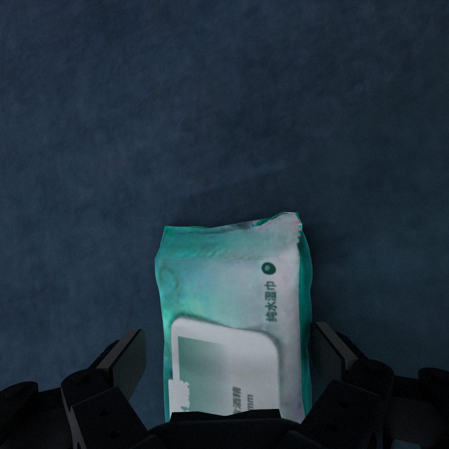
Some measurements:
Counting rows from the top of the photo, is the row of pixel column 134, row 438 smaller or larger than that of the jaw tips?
larger
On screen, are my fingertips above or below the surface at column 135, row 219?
below
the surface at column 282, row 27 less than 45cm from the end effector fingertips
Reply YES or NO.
YES
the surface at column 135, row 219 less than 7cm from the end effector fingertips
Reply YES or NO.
NO
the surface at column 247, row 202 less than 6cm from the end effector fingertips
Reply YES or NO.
NO
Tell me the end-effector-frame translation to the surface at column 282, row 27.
3.5cm right / 18.8cm up / 3.7cm forward
